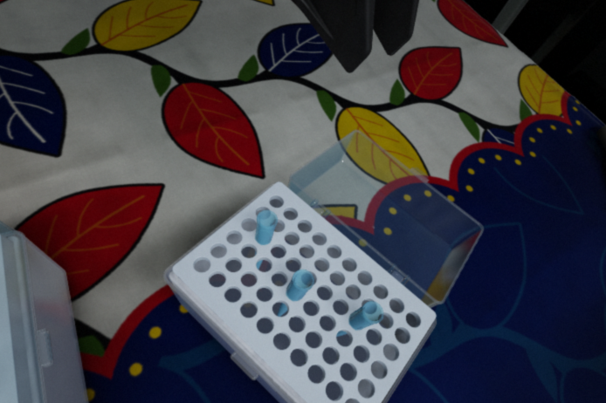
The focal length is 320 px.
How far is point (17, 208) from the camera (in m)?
0.210
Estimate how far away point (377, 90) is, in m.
0.323
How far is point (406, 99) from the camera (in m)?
0.326
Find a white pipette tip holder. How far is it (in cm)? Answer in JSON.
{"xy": [395, 228], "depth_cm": 24.5}
